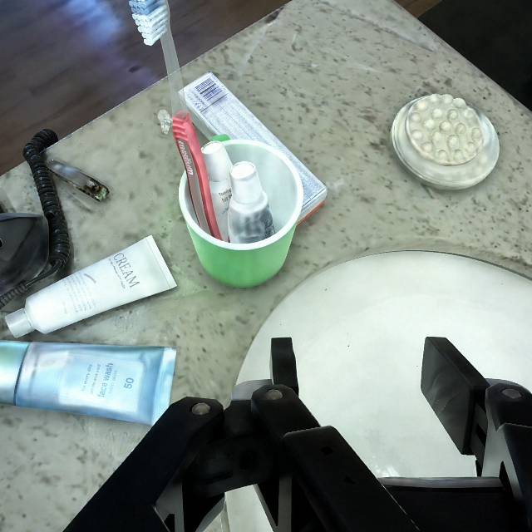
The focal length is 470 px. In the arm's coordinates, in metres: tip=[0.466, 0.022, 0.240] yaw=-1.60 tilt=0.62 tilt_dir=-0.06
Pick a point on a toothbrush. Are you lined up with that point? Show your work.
Toothbrush: pixel (151, 27)
Spot straight below the gripper: (288, 412)
Error right in the picture ≈ -0.082 m
Error up in the picture ≈ 0.147 m
Picture right, in the arm's axes = (cos(yaw), sin(yaw)) = (cos(-1.60), sin(-1.60)) = (-0.029, -1.000)
Picture up, in the arm's axes = (-sin(yaw), cos(yaw)) = (1.000, -0.029)
Move = error right × picture right + error up × picture up = -0.082 × (-0.029, -1.000) + 0.147 × (1.000, -0.029) = (0.149, 0.078) m
Target = tip + move = (0.466, 0.022) + (0.149, 0.078) = (0.615, 0.100) m
Length of the move = √(0.149² + 0.078²) = 0.168 m
Lined up (within 0.02 m)? 0.168 ≥ 0.02, so no
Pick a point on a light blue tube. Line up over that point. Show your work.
Light blue tube: pixel (138, 397)
Spot straight below the gripper: (288, 412)
Error right in the picture ≈ -0.112 m
Error up in the picture ≈ 0.003 m
Picture right, in the arm's axes = (cos(yaw), sin(yaw)) = (cos(-1.60), sin(-1.60)) = (-0.029, -1.000)
Picture up, in the arm's axes = (-sin(yaw), cos(yaw)) = (1.000, -0.029)
Move = error right × picture right + error up × picture up = -0.112 × (-0.029, -1.000) + 0.003 × (1.000, -0.029) = (0.006, 0.112) m
Target = tip + move = (0.466, 0.022) + (0.006, 0.112) = (0.472, 0.134) m
Length of the move = √(0.006² + 0.112²) = 0.112 m
Lined up already (within 0.02 m)? 0.112 ≥ 0.02, so no
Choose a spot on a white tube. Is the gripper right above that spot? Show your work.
White tube: pixel (105, 288)
Spot straight below the gripper: (288, 412)
Error right in the picture ≈ -0.138 m
Error up in the picture ≈ 0.075 m
Picture right, in the arm's axes = (cos(yaw), sin(yaw)) = (cos(-1.60), sin(-1.60)) = (-0.029, -1.000)
Picture up, in the arm's axes = (-sin(yaw), cos(yaw)) = (1.000, -0.029)
Move = error right × picture right + error up × picture up = -0.138 × (-0.029, -1.000) + 0.075 × (1.000, -0.029) = (0.079, 0.136) m
Target = tip + move = (0.466, 0.022) + (0.079, 0.136) = (0.545, 0.158) m
Length of the move = √(0.079² + 0.136²) = 0.157 m
Lined up (within 0.02 m)? 0.157 ≥ 0.02, so no
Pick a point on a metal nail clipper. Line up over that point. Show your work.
Metal nail clipper: pixel (76, 175)
Spot straight below the gripper: (288, 412)
Error right in the picture ≈ -0.175 m
Error up in the picture ≈ 0.171 m
Picture right, in the arm's axes = (cos(yaw), sin(yaw)) = (cos(-1.60), sin(-1.60)) = (-0.029, -1.000)
Picture up, in the arm's axes = (-sin(yaw), cos(yaw)) = (1.000, -0.029)
Move = error right × picture right + error up × picture up = -0.175 × (-0.029, -1.000) + 0.171 × (1.000, -0.029) = (0.176, 0.170) m
Target = tip + move = (0.466, 0.022) + (0.176, 0.170) = (0.642, 0.192) m
Length of the move = √(0.176² + 0.170²) = 0.245 m
Lined up already (within 0.02 m)? 0.245 ≥ 0.02, so no
